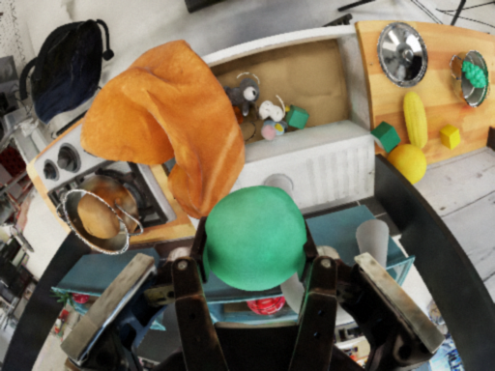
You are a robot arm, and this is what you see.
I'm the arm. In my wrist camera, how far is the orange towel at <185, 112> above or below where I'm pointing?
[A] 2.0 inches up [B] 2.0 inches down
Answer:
A
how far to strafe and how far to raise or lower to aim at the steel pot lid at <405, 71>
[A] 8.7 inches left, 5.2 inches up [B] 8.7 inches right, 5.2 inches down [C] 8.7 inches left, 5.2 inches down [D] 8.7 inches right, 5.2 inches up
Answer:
D
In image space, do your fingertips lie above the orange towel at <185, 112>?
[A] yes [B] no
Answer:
B
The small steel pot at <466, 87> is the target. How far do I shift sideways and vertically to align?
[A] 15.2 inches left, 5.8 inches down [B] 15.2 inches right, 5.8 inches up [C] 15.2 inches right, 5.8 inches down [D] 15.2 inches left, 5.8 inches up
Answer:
B
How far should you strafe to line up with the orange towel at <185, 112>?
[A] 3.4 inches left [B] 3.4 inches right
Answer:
A
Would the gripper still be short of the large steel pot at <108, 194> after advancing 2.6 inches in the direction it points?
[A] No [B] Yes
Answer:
B
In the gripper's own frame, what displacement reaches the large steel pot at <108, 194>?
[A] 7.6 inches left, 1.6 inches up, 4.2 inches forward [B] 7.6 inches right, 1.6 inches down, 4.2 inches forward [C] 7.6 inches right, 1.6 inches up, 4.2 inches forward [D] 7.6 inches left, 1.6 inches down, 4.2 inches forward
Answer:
D
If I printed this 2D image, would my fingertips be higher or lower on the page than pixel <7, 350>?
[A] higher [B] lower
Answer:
A
